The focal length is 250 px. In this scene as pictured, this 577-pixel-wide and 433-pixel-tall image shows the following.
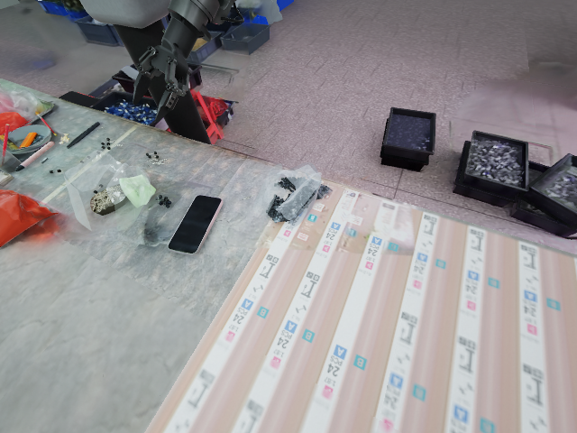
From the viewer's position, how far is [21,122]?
33.76 inches

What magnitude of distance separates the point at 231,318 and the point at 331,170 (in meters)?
1.392

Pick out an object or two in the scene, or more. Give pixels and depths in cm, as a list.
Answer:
- phone (198, 210): 61.3 cm
- grey dish (17, 141): 83.7 cm
- clear bag (114, 177): 58.0 cm

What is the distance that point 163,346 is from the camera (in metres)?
0.455

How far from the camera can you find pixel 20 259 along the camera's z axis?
58.0cm

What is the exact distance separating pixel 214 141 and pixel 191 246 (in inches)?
62.80

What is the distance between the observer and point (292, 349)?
43.9 cm

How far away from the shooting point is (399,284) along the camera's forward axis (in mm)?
491

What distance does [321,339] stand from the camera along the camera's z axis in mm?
445

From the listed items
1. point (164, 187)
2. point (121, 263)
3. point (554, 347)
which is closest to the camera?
point (554, 347)

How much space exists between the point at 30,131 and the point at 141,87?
68.6 cm

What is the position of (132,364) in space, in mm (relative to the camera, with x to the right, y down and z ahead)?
(-279, 264, 442)

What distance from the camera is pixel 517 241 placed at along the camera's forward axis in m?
0.526

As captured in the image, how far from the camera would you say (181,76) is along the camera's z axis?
0.464 meters

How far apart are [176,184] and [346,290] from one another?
1.712 feet

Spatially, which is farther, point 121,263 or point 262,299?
point 121,263

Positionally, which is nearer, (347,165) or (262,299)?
(262,299)

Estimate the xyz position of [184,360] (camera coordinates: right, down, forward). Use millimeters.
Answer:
(-185, 256, 440)
